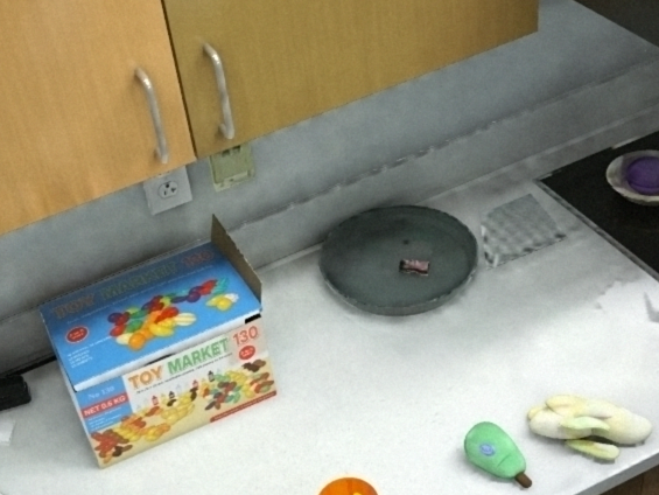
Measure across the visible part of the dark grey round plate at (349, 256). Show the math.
Actual span ≈ 25.9 cm
Edges: (318, 260), (478, 260)
Span in pixels = 478 − 318 = 160 px
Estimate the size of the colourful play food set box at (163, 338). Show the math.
Actual span ≈ 29.2 cm
Edges: (65, 381), (261, 297)
Span in pixels = √((261 − 65)² + (381 − 297)²) = 213 px
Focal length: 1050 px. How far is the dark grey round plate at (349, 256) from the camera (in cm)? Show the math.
Distance = focal length × actual span / span in pixels = 1050 × 25.9 / 160 = 170.0 cm
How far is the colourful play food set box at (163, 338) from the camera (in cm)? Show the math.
Distance = focal length × actual span / span in pixels = 1050 × 29.2 / 213 = 143.9 cm
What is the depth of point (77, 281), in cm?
166.4
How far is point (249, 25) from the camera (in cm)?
112.4
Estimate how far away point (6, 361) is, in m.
1.672
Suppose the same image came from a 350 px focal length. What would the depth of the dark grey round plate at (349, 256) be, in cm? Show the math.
Distance = focal length × actual span / span in pixels = 350 × 25.9 / 160 = 56.7 cm
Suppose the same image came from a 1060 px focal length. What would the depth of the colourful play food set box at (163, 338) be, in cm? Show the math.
Distance = focal length × actual span / span in pixels = 1060 × 29.2 / 213 = 145.3 cm
